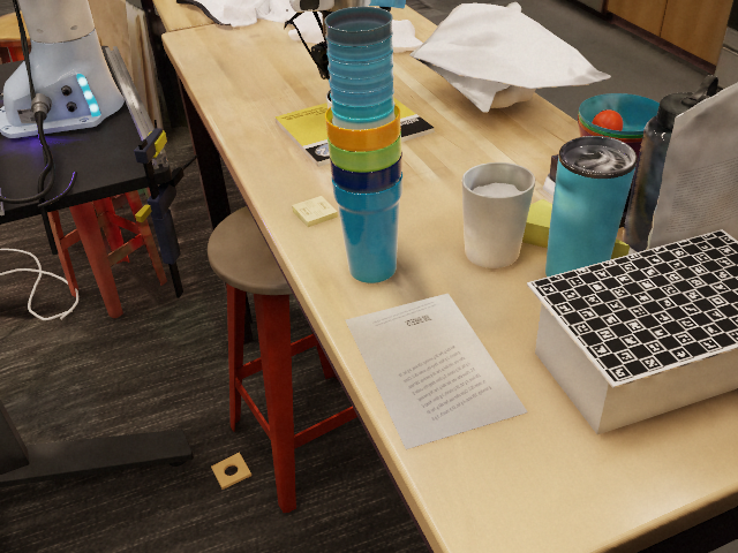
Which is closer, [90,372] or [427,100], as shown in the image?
[427,100]

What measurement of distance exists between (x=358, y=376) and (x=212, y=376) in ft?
4.888

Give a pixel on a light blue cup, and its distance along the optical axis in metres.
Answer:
(355,24), 0.820 metres

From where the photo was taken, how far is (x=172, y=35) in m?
1.742

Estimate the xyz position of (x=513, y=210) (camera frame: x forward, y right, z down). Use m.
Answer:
(0.912, 0.181, -0.083)

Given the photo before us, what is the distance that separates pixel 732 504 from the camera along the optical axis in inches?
28.05

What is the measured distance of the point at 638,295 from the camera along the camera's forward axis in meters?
0.770

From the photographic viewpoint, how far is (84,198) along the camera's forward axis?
1144 mm

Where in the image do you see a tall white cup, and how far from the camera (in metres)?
(482, 234), 0.941 metres

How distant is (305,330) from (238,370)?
466 mm

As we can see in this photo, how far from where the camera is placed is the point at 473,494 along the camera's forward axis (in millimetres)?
706

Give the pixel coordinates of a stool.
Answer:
(242, 255)

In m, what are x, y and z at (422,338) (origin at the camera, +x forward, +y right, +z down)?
(0.879, 0.065, 0.074)

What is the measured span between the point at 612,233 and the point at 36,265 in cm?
238.0

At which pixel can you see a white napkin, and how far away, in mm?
(496, 66), 1254 mm

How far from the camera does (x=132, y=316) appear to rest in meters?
2.467

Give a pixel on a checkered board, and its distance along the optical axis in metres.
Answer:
(617, 325), 0.736 metres

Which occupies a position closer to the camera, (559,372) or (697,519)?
(697,519)

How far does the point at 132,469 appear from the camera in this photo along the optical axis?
1982mm

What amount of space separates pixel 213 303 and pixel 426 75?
1306 millimetres

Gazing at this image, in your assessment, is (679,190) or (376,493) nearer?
(679,190)

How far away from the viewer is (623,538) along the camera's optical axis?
664mm

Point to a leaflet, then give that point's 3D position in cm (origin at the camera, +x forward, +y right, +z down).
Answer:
(431, 360), at (84.9, 7.3, 9.7)
